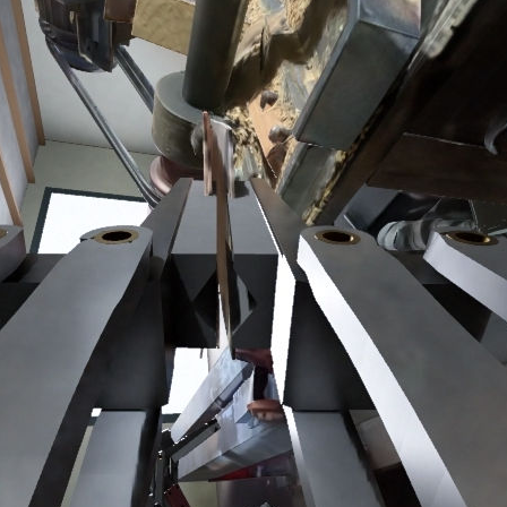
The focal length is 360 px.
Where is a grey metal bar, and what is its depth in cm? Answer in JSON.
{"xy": [393, 39], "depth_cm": 18.4}
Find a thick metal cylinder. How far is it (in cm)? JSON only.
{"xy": [198, 80], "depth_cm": 34.7}
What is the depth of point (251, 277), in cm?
6.1
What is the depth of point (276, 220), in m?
0.074
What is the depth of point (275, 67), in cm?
32.4
